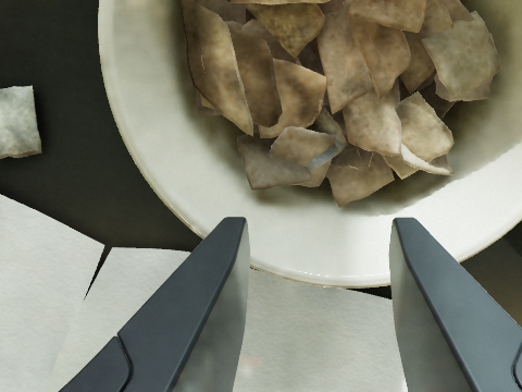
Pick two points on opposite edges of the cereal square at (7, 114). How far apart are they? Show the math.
Physical size: about 2.3 cm
Edge pixels: (3, 89), (14, 157)
Apparent size = sqrt((14 - 3)^2 + (157 - 89)^2) = 69 px
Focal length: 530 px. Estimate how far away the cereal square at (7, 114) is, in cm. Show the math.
Depth = focal length * physical size / apparent size = 530 * 2.3 / 69 = 17.7 cm
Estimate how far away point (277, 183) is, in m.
0.144
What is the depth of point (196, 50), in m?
0.136
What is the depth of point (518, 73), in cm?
14.3
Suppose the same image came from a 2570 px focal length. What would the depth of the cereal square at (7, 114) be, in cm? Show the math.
Depth = focal length * physical size / apparent size = 2570 * 2.3 / 69 = 85.7 cm
